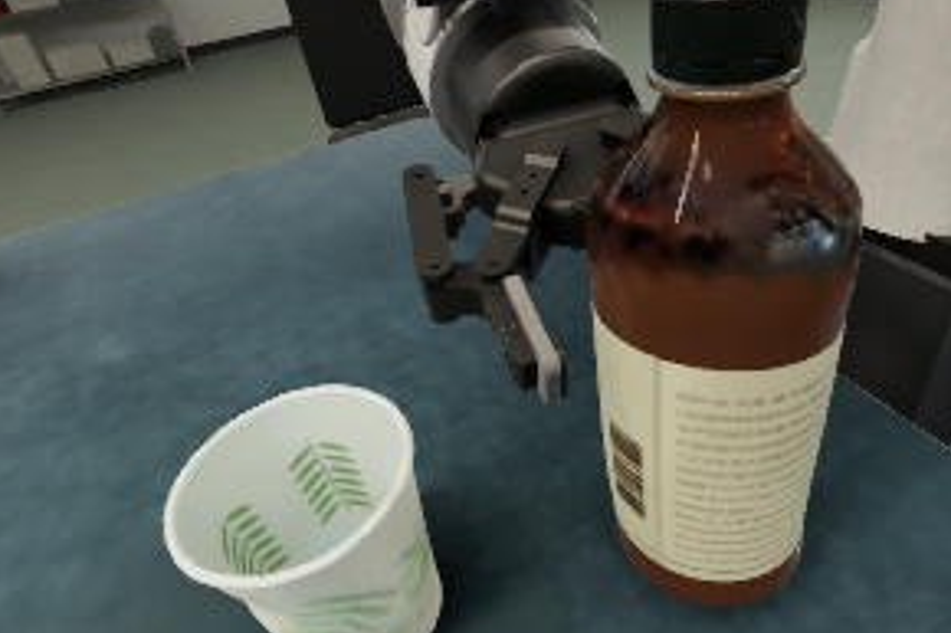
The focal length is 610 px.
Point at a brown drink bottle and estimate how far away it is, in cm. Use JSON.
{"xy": [726, 460], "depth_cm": 16.1}
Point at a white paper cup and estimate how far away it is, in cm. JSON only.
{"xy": [329, 582], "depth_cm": 16.4}
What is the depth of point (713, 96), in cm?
11.9
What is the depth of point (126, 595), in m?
0.249
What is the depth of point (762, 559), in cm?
19.5
